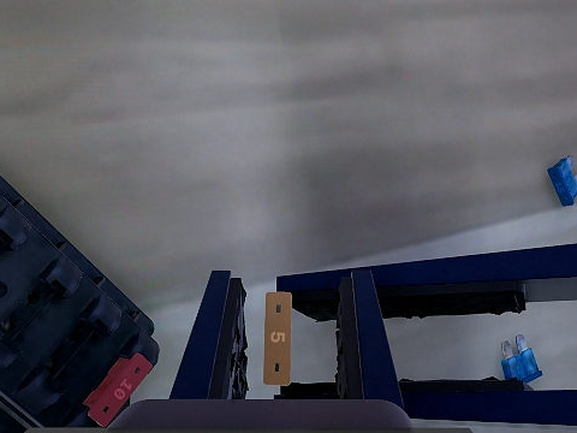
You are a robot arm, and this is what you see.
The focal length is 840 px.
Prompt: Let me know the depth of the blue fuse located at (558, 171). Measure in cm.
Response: about 35.9 centimetres

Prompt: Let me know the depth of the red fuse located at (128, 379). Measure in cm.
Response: about 20.8 centimetres

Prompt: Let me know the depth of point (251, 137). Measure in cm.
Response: about 27.8 centimetres

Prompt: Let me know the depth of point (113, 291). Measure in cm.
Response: about 24.1 centimetres

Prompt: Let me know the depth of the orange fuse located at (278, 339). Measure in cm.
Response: about 17.1 centimetres

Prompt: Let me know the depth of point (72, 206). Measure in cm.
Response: about 24.2 centimetres

